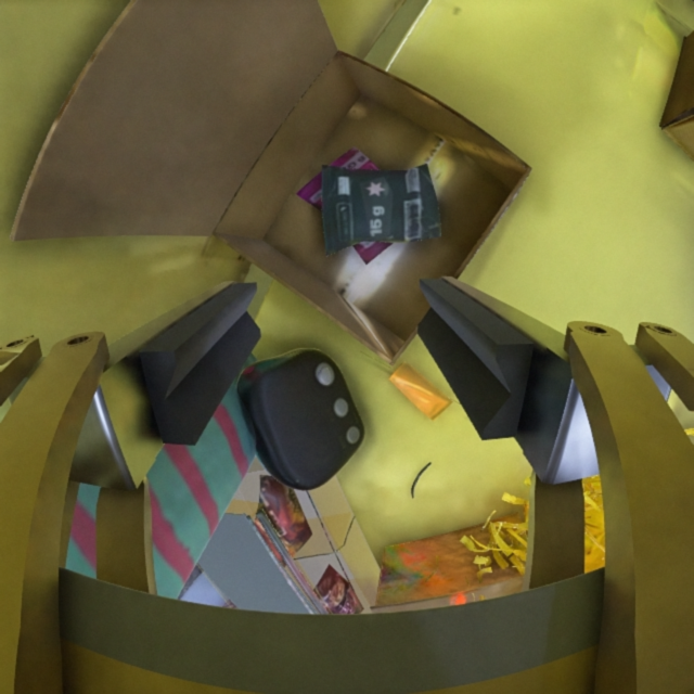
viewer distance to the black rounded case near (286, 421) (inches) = 7.2
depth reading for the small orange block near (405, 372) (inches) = 8.1
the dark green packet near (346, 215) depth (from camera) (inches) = 7.1
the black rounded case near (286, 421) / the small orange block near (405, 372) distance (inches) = 2.9
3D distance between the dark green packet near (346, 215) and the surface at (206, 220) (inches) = 2.9
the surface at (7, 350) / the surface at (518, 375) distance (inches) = 3.7
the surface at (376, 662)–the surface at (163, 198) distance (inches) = 5.2
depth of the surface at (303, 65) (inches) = 4.6
